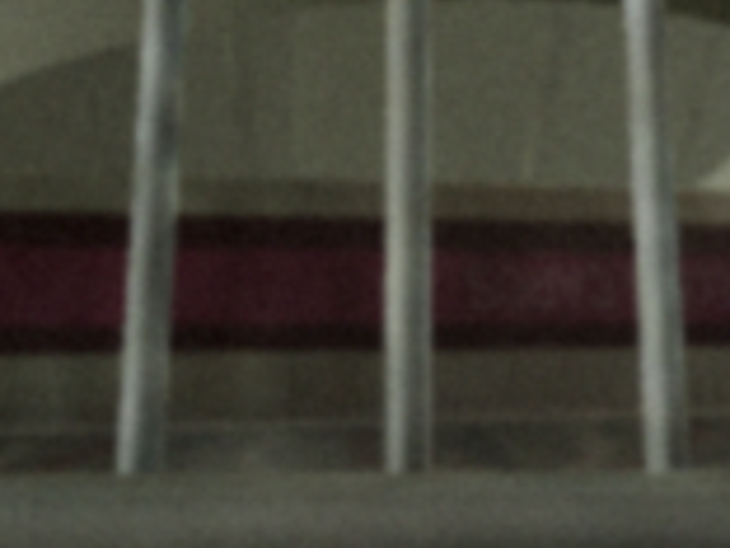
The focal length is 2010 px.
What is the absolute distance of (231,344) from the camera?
13.4 cm

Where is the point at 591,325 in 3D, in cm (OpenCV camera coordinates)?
(1.6, 0.4, 14.2)

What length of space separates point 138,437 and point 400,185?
19 mm

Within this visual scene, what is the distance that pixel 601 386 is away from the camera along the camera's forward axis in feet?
0.460

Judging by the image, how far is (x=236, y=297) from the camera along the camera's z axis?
0.135 m

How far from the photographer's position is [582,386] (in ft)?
0.458

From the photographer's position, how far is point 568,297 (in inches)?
5.61

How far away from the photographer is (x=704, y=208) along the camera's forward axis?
150mm

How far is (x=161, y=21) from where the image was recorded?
0.371 ft

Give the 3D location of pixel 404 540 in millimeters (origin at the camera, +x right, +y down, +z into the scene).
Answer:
(2, 13, 97)

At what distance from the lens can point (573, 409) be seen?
13.9cm

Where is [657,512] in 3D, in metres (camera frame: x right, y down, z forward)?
(0.014, 0.012, 0.096)

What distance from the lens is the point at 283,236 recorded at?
0.138 m
